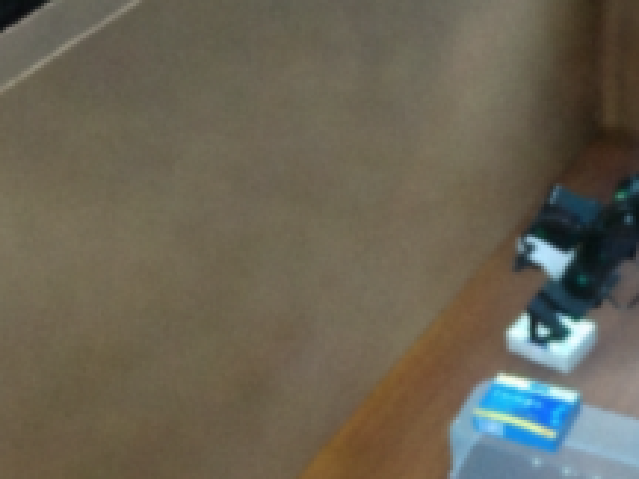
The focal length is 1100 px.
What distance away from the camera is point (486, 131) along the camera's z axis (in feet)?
5.645

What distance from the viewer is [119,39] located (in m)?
1.080

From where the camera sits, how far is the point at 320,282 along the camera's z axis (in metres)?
1.461

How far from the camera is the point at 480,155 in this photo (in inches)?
67.92

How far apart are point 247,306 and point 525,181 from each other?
0.716 m

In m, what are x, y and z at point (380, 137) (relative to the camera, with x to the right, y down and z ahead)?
(0.083, -0.136, 1.484)

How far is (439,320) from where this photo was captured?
1.742 m

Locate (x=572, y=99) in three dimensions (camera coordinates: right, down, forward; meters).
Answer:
(0.452, -0.249, 1.950)

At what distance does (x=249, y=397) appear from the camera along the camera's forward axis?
1399 mm

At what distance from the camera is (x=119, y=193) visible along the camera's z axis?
3.707ft

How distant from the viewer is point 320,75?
4.416ft

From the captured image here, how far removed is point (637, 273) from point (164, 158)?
886mm
